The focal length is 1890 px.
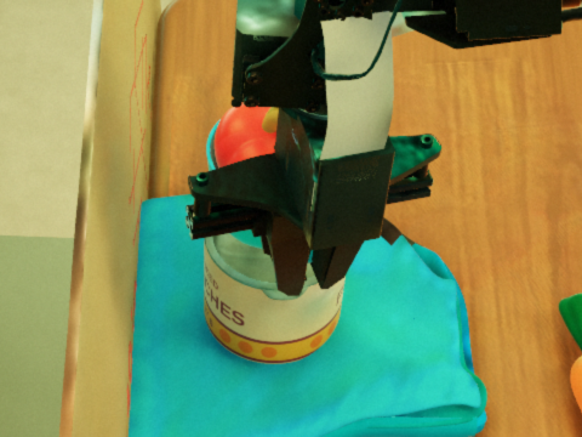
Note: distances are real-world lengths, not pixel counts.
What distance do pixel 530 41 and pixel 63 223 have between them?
0.891m

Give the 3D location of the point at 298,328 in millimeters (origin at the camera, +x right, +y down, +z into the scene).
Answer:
(3, 47, 816)

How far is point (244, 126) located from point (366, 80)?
5.15 inches

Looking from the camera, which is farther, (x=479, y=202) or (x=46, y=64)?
(x=46, y=64)

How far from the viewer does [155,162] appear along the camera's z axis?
929 mm

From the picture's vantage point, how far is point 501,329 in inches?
34.34

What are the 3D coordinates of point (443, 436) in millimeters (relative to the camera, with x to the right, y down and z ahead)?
(66, 95, 823)

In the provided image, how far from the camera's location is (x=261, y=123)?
2.502 feet

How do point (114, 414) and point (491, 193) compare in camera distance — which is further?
point (491, 193)

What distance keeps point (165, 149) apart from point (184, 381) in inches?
5.91

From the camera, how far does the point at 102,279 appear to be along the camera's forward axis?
73.0 cm

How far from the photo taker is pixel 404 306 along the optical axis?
85.4cm

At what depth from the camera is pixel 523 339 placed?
0.869m

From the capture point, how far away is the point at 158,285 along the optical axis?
2.826 feet

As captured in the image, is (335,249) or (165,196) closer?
(335,249)

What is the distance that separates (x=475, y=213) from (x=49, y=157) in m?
1.012

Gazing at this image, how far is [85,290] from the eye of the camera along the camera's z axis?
67.7 cm
